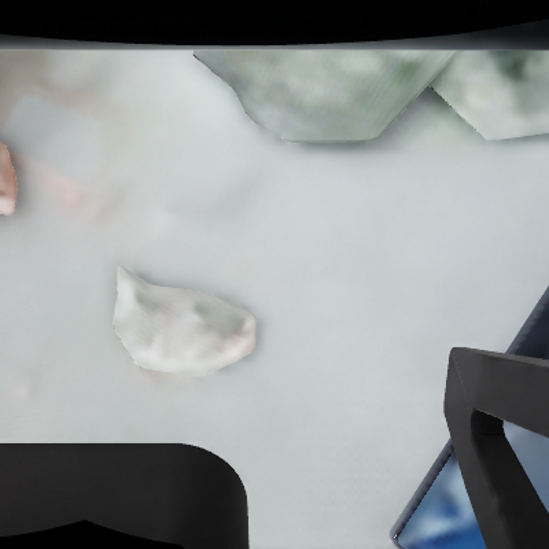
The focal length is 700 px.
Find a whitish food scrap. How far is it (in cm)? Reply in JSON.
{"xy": [181, 334], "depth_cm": 26.2}
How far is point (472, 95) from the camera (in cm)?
27.1
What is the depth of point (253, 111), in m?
0.27
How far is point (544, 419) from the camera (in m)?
0.10
